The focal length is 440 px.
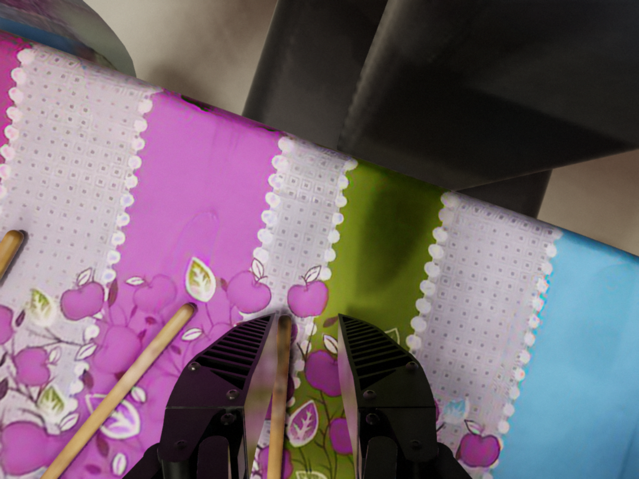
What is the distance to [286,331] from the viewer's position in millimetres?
194

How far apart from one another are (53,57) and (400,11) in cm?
16.4

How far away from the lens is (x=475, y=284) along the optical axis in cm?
20.4

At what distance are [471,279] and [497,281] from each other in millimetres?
13

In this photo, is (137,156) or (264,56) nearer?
(137,156)

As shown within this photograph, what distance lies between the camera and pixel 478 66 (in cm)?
21.2

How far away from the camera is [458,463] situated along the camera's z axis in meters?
0.105

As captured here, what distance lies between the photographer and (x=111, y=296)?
0.197 m

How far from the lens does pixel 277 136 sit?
0.198 m

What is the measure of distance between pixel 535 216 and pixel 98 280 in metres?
0.618

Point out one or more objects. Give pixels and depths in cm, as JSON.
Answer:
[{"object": "wooden chopstick", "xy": [273, 442], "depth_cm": 19.6}]

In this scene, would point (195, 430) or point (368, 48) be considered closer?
point (195, 430)

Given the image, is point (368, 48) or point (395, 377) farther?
point (368, 48)

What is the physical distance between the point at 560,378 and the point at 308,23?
564mm

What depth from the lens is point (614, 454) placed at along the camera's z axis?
21.0 centimetres

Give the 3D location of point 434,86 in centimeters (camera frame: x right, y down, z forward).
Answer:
(6.6, -8.8, 25.1)

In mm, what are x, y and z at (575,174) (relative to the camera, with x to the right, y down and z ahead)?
(533, -135, 909)

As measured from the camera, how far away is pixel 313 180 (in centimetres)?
19.9
